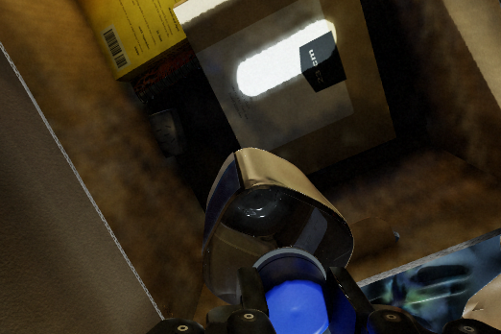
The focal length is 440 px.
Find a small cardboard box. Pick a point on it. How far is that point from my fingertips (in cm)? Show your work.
Where the fingertips would meet: pixel (289, 290), depth ≈ 16.9 cm
Small cardboard box: pixel (316, 66), depth ≈ 44.4 cm
Forward = object depth − fingertip depth = 44.4 − 16.9 = 27.5 cm
Right of the fingertips ≈ 7.2 cm
Down from the fingertips ≈ -18.7 cm
Distance = √(forward² + right² + down²) = √(27.5² + 7.2² + (-18.7)²) = 34.0 cm
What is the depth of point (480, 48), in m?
0.322
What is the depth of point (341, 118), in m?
0.476
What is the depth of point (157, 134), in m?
0.543
